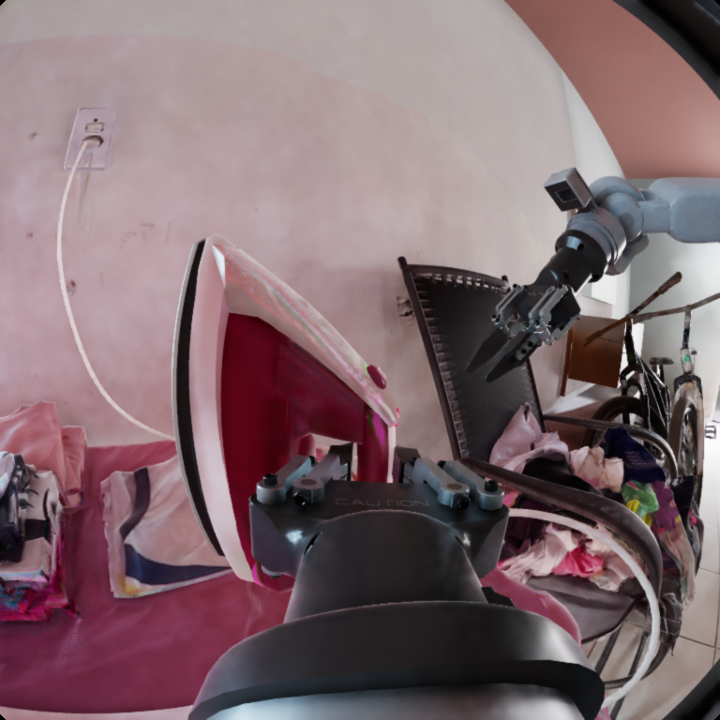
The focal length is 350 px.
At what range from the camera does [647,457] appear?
549 millimetres

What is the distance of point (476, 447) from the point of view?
0.729 metres

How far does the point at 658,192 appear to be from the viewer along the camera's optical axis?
11.45 inches

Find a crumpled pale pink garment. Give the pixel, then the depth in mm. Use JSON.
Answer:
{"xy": [545, 549], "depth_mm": 520}

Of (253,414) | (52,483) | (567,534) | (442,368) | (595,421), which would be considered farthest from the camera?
(595,421)

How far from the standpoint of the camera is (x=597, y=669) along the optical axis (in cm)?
41.1

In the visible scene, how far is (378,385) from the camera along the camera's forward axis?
18.3cm

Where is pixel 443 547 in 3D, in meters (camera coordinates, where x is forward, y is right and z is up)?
(0.070, 0.019, -0.043)

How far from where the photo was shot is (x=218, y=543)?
17.7 centimetres

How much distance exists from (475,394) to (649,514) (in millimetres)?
475

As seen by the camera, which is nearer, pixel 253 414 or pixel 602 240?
pixel 253 414

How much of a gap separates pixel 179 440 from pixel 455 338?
2.315ft

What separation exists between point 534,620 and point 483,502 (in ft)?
0.255

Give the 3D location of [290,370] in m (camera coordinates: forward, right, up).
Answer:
(0.169, -0.034, -0.005)

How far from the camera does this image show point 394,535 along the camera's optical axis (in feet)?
0.234

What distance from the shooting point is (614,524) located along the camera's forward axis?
14.80 inches

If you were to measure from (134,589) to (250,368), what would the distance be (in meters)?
0.229

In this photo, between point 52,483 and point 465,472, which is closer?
point 465,472
